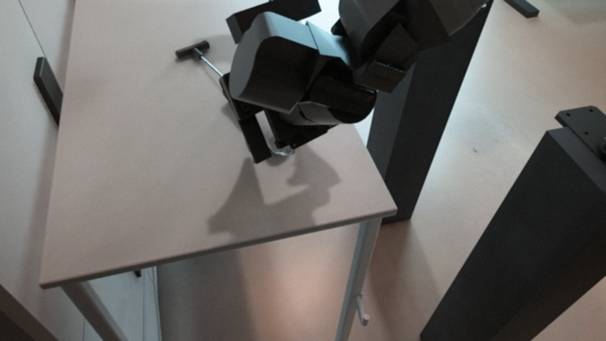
[request] What's the distance between the surface at (23,265) and the surface at (425,316)?
A: 1.77 m
B: 1.04 m
C: 0.61 m
D: 0.36 m
[reply] B: 1.04 m
[request] Report the depth value at the surface at (425,316).
A: 0.66 m
B: 0.19 m
C: 1.22 m
D: 0.35 m
[reply] C: 1.22 m
[request] Is the surface at (432,229) at less than 0.57 m from the camera?
A: No
B: Yes
[reply] A: No
[request] How far away does the surface at (57,193) sit from the point where this was shot?
A: 1.07 m
B: 0.51 m
C: 0.24 m
D: 0.11 m
[reply] B: 0.51 m
[request] So how far away from us is the surface at (233,118) in this picture?
A: 0.61 m
B: 1.06 m
[reply] A: 0.61 m
[request] What depth would a depth sensor at the camera report for the surface at (262,198)?
A: 0.51 m
B: 1.09 m
[reply] A: 0.51 m
